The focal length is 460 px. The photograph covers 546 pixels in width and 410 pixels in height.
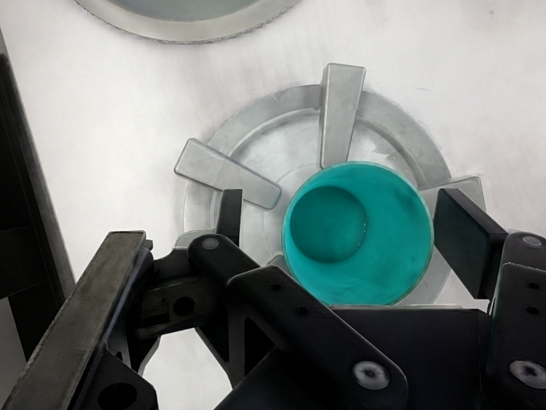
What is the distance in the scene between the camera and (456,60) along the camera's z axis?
22.9 cm

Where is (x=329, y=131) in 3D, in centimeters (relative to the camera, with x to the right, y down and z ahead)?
(2.5, -3.3, 20.2)

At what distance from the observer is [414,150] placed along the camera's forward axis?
217mm

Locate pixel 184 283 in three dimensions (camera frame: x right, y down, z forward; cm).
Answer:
(-2.2, 1.9, 11.3)

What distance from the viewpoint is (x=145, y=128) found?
0.225 metres

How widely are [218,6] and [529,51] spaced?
6.80 inches

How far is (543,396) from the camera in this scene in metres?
0.071

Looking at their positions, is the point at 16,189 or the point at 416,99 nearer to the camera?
the point at 416,99

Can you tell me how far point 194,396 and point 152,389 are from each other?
16.8cm

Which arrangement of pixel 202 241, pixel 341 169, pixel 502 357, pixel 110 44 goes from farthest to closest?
pixel 110 44
pixel 341 169
pixel 202 241
pixel 502 357

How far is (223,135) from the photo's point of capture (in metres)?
0.214

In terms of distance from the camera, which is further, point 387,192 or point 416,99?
point 416,99

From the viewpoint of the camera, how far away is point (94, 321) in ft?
0.276

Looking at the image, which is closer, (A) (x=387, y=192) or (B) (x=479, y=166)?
(A) (x=387, y=192)

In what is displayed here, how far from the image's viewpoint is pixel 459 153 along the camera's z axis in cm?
23.0

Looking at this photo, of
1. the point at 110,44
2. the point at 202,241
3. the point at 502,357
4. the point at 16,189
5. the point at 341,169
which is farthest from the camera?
the point at 16,189

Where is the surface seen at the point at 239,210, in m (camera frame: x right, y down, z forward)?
(-0.010, 0.002, 0.142)

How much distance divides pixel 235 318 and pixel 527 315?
2.27 inches

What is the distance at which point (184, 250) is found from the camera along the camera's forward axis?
126mm

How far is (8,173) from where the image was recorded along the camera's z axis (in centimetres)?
62.9

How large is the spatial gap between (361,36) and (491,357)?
0.184 m

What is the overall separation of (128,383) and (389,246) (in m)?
0.127
